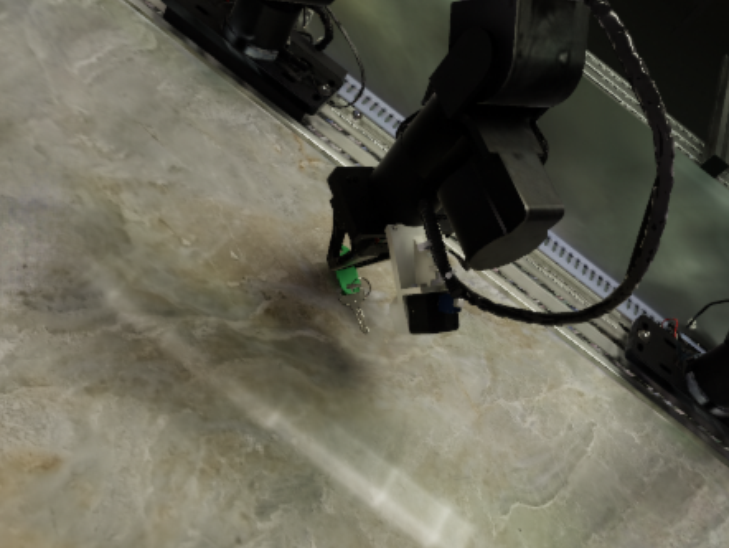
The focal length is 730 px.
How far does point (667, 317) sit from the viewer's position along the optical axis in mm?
869

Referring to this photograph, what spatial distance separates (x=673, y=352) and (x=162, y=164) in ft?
1.866

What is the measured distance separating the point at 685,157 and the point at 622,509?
2.172 ft

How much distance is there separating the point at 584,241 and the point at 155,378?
1.832ft

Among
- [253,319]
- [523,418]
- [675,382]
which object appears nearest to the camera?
[253,319]

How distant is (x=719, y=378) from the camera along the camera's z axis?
2.444 ft

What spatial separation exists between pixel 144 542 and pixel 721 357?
0.589m

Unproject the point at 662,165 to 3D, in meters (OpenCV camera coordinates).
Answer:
(0.163, -0.059, 0.404)

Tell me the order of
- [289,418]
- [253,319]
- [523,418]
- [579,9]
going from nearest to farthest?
[579,9] → [289,418] → [253,319] → [523,418]

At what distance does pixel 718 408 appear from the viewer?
0.758m

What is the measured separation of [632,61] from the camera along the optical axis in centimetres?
40.2

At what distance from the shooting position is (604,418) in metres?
0.724

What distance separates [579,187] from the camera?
3.096 feet

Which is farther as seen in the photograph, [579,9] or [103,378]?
[103,378]

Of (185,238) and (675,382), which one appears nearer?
(185,238)

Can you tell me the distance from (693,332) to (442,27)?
0.519m

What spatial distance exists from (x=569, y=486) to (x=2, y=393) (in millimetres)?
475

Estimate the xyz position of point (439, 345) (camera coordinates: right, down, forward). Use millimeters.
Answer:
(70, 67, 677)

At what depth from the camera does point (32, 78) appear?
24.94 inches

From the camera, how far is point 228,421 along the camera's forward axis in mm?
535

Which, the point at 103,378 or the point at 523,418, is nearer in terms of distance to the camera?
the point at 103,378

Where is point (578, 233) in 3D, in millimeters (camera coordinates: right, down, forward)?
(257, -48, 883)

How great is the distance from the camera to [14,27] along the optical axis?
2.157 feet
